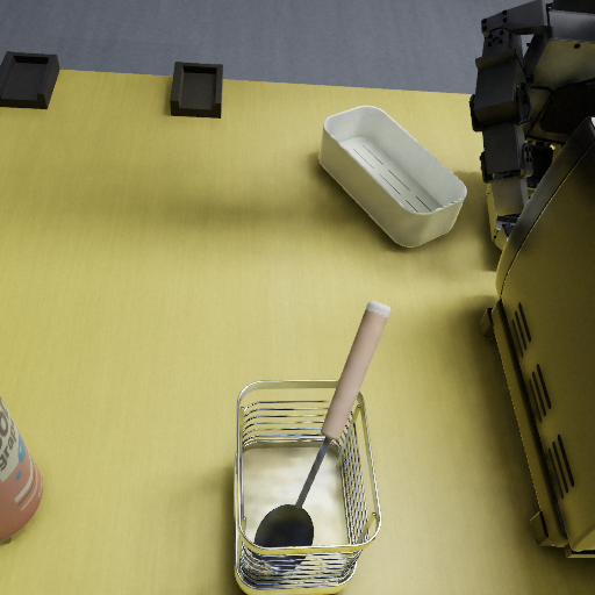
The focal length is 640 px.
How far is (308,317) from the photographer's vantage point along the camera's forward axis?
549 millimetres

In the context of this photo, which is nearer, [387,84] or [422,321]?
[422,321]

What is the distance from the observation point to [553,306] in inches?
17.01

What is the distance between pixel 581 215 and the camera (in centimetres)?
40.9

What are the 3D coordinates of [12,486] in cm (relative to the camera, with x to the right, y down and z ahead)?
(-16.7, 11.1, 37.8)

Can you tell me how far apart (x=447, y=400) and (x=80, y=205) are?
0.376 meters

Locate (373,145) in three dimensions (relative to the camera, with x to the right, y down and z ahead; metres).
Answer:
(0.081, -0.162, 0.686)

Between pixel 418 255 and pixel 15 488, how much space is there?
392 millimetres

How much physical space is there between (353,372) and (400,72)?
6.462 ft

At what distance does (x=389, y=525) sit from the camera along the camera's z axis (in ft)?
1.461

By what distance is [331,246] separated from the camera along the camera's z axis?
60.3 centimetres

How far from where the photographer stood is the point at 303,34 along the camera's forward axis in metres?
2.244

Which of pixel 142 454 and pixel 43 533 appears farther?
pixel 142 454

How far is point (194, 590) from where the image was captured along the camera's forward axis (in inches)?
16.05

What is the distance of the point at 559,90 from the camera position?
544 mm

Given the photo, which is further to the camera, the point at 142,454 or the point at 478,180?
the point at 478,180

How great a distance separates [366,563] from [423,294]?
0.796 feet
